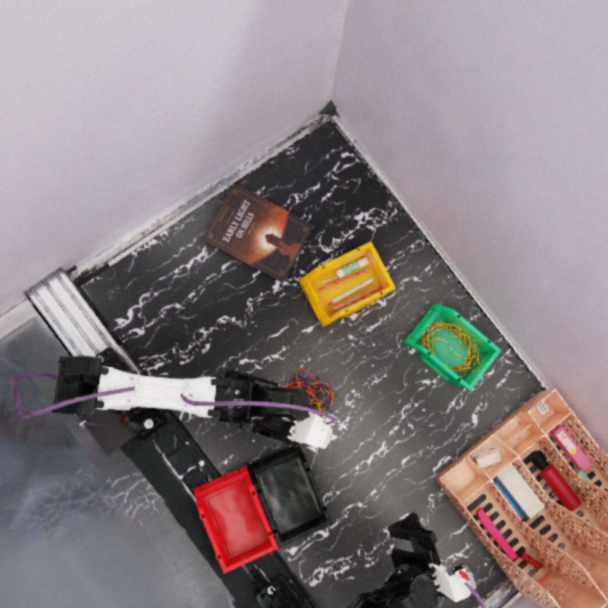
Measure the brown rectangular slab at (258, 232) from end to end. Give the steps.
Actual size: about 20.9 cm
Opposite edges: (217, 211), (298, 254)
Size in the image = sqrt((298 - 217)^2 + (254 - 211)^2) = 92 px
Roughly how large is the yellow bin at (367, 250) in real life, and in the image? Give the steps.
Actual size: about 18.6 cm
Opposite edges: (309, 303), (383, 266)
Size in the image = sqrt((383 - 309)^2 + (303 - 266)^2) = 83 px
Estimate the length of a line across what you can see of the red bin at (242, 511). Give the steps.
Actual size: about 18.6 cm
Opposite edges: (217, 477), (251, 561)
Size in the image = sqrt((251 - 217)^2 + (561 - 477)^2) = 91 px
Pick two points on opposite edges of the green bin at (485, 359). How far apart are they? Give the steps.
Actual size: about 18.7 cm
Opposite edges: (420, 320), (484, 373)
Size in the image = sqrt((484 - 420)^2 + (373 - 320)^2) = 83 px
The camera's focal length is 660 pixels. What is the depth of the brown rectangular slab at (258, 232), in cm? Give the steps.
Distance from the camera = focal length * actual size / size in the image = 660 * 20.9 / 92 = 149.9 cm
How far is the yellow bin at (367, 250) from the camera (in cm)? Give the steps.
Distance from the camera = focal length * actual size / size in the image = 660 * 18.6 / 83 = 147.9 cm
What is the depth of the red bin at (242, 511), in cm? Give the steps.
Distance from the camera = focal length * actual size / size in the image = 660 * 18.6 / 91 = 134.9 cm
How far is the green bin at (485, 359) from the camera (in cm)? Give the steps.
Distance from the camera = focal length * actual size / size in the image = 660 * 18.7 / 83 = 148.7 cm
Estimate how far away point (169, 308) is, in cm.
147.2
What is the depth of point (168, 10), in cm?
94.3
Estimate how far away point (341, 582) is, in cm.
144.2
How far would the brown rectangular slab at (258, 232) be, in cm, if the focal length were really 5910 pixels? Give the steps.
Distance from the camera = focal length * actual size / size in the image = 5910 * 20.9 / 92 = 1342.6 cm
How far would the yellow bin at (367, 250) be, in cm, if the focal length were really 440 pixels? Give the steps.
Distance from the camera = focal length * actual size / size in the image = 440 * 18.6 / 83 = 98.6 cm
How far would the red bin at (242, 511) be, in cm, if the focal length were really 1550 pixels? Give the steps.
Distance from the camera = focal length * actual size / size in the image = 1550 * 18.6 / 91 = 316.8 cm
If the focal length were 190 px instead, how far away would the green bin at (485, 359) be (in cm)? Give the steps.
Distance from the camera = focal length * actual size / size in the image = 190 * 18.7 / 83 = 42.8 cm
